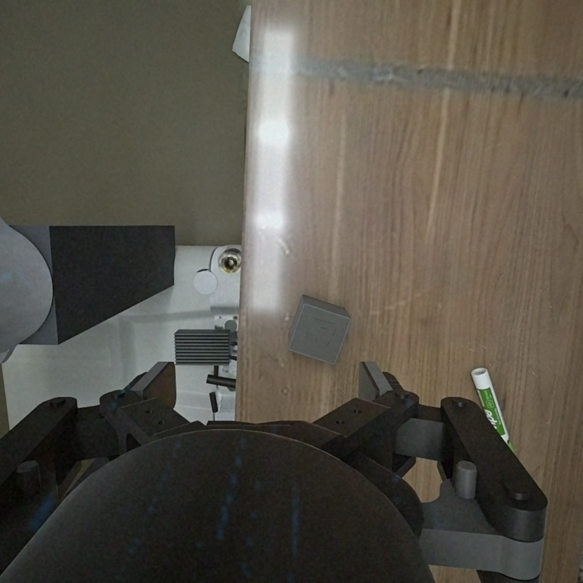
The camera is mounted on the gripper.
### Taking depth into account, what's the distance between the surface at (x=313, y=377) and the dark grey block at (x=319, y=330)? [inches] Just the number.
3.6

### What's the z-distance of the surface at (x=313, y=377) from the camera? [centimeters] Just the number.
49.3

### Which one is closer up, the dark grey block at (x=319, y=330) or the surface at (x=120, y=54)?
dark grey block at (x=319, y=330)

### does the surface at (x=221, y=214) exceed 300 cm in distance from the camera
no

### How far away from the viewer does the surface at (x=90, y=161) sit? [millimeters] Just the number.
1277

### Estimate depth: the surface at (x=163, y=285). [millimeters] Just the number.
890

